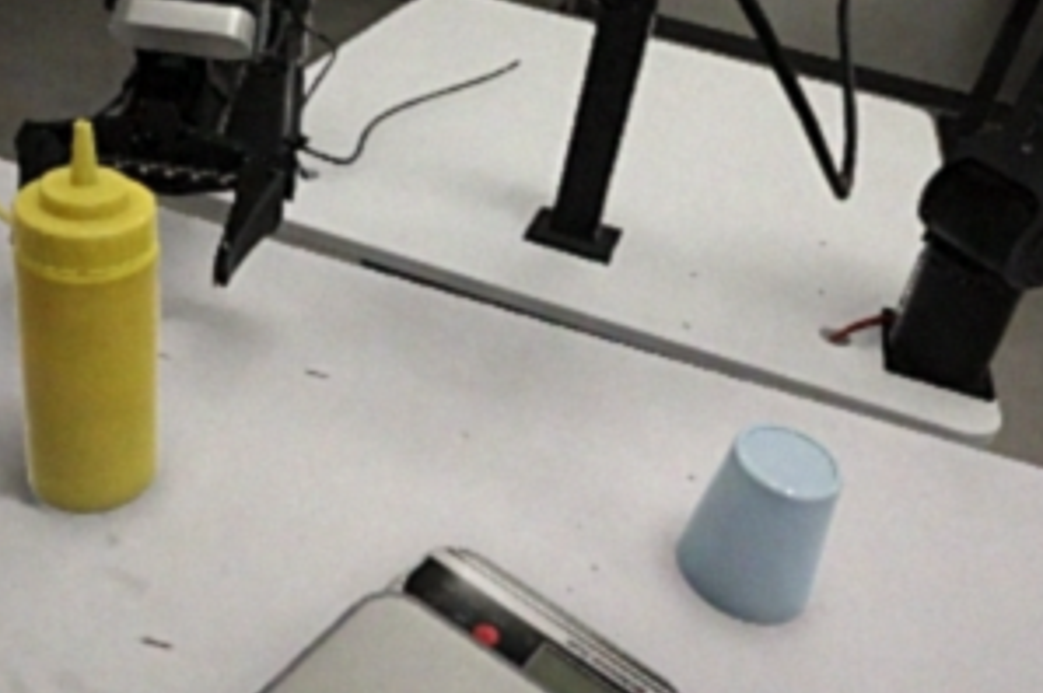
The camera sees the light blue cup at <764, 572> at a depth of 51 cm.
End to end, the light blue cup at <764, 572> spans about 10 cm.
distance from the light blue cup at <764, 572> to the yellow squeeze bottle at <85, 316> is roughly 35 cm
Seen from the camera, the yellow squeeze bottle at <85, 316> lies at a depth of 45 cm.
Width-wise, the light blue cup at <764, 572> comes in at 7 cm.
